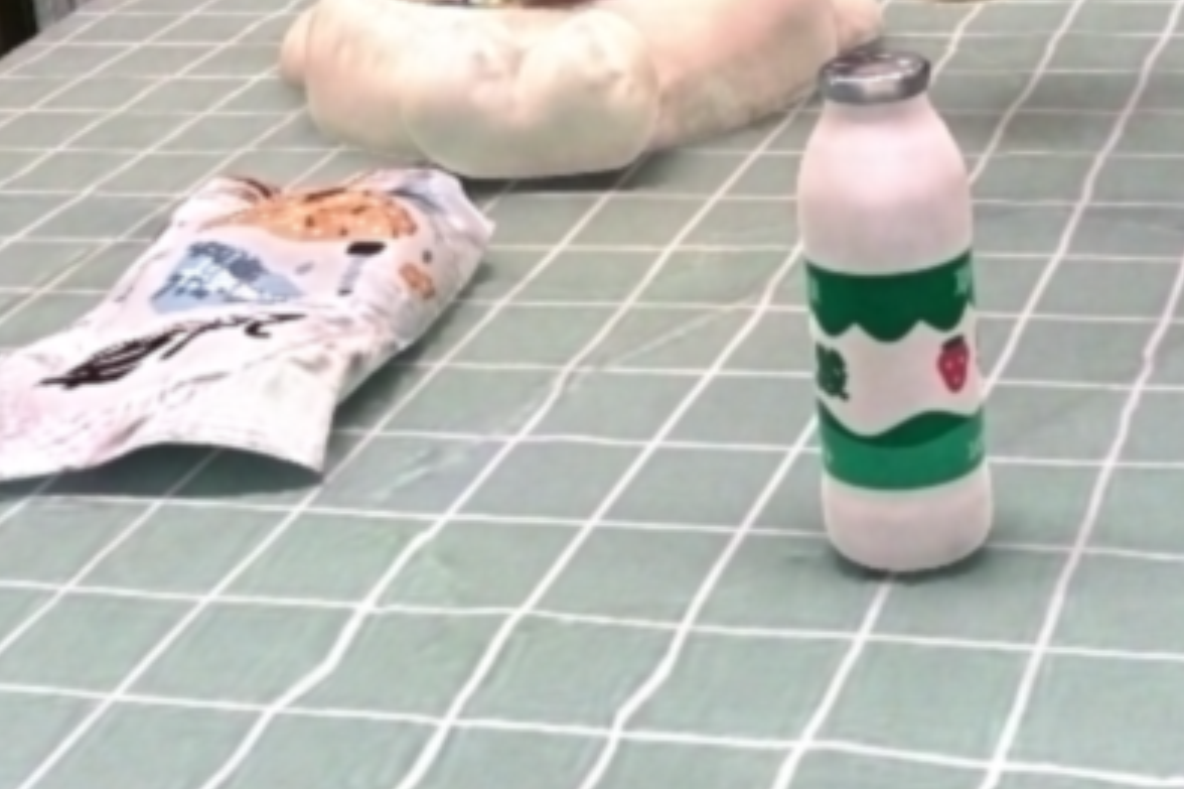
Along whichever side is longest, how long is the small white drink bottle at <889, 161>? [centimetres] Approx. 11.5 cm.
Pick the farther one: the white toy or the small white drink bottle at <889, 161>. The white toy.
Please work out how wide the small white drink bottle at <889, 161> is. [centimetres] Approx. 3.6 cm.
